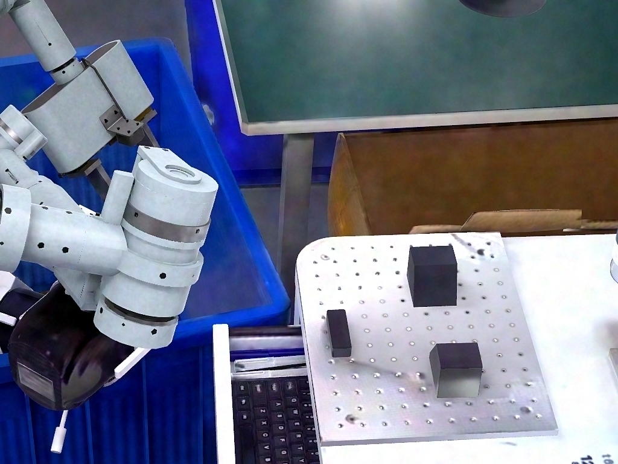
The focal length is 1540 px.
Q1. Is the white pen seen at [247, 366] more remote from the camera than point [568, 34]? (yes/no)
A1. no

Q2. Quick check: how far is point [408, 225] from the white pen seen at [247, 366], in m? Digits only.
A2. 0.6

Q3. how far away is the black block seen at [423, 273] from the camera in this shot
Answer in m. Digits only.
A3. 1.8

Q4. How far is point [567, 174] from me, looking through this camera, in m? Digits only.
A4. 2.4

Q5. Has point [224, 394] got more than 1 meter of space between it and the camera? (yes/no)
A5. yes

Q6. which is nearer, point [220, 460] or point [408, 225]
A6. point [220, 460]

